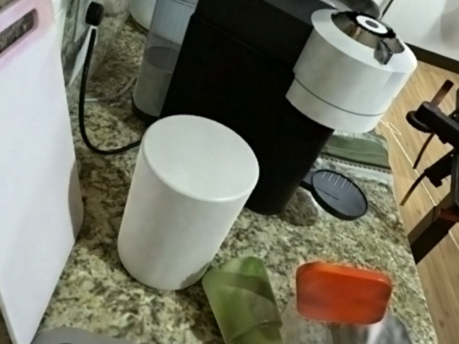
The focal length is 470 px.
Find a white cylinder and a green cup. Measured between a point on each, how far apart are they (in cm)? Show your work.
White cylinder: pixel (179, 170), depth ~ 46.9 cm
Green cup: pixel (252, 306), depth ~ 50.4 cm
Difference across the image ~ 16.9 cm
Depth difference = 50.4 - 46.9 = 3.5 cm
Total distance = sqrt(difference across the image**2 + depth difference**2) = sqrt(16.9**2 + 3.5**2) = 17.3 cm
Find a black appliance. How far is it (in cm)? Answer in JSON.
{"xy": [258, 35], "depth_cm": 58.9}
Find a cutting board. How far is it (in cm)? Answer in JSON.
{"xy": [0, 127], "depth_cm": 37.4}
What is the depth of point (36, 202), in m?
0.456
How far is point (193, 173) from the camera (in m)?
0.472
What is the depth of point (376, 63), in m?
0.519
